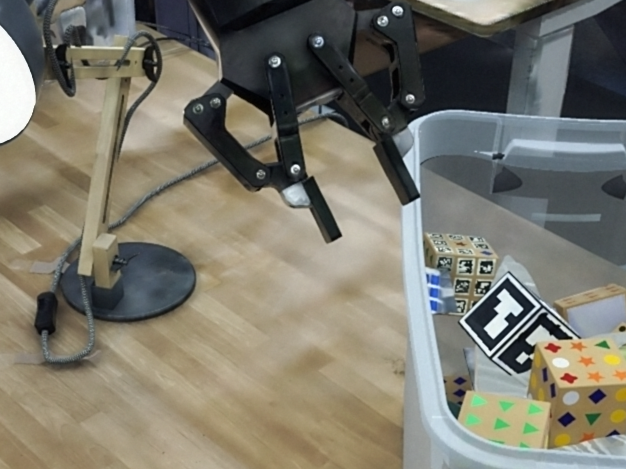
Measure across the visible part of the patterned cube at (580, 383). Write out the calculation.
True span: about 7.2 cm
Edges: (573, 340), (591, 439)
Apparent span = sqrt((591 - 573)^2 + (439 - 340)^2) = 101 px
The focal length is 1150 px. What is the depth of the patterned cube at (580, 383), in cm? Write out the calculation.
Distance = focal length * true span / apparent span = 1150 * 7.2 / 101 = 82.0 cm
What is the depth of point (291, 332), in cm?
122.5
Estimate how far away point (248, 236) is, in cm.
137.1
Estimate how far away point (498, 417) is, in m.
0.742
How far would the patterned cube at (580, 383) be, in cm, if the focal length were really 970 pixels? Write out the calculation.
Distance = focal length * true span / apparent span = 970 * 7.2 / 101 = 69.1 cm
